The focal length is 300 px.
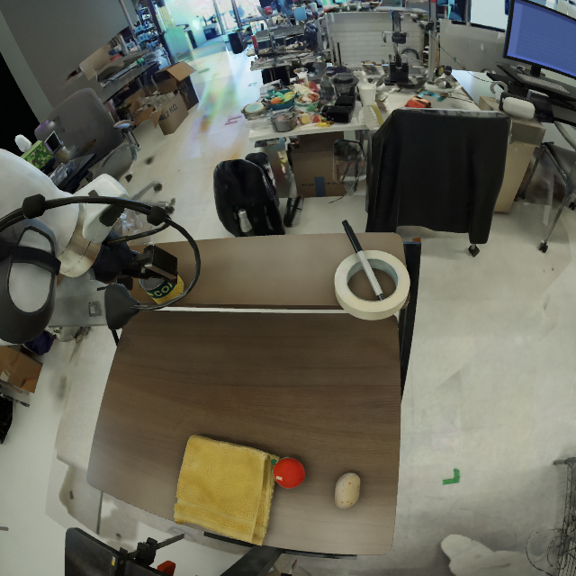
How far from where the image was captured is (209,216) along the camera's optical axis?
1.889 meters

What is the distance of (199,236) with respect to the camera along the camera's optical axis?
70.99 inches

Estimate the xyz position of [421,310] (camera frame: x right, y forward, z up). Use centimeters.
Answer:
(61.9, 129.0, -10.6)

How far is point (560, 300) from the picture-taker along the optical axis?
3.745 ft

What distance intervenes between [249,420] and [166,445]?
0.180 metres

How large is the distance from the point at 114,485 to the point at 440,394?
1.171 m

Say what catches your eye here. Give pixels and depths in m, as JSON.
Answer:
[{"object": "slim cylinder", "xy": [364, 263], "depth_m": 0.439}, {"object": "yellow towel", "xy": [220, 500], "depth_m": 0.407}, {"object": "draped chair", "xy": [436, 177], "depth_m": 0.985}, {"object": "beige oval toy", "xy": [343, 485], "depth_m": 0.384}, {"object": "red plushie", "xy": [285, 468], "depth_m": 0.402}]

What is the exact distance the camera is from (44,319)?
19.7 centimetres

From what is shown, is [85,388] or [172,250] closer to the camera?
[172,250]

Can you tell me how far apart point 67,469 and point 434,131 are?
7.510 feet

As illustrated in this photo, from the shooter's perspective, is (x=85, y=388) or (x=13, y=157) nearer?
(x=13, y=157)

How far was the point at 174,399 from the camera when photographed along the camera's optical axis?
54.1 cm

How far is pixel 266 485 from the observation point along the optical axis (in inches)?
16.55

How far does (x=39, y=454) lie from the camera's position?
3.798 feet

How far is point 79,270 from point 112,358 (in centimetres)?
143.3

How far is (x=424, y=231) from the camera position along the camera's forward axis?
1.527 metres

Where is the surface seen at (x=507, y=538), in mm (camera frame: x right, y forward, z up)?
(884, 663, -1011)

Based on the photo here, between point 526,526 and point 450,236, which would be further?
point 450,236
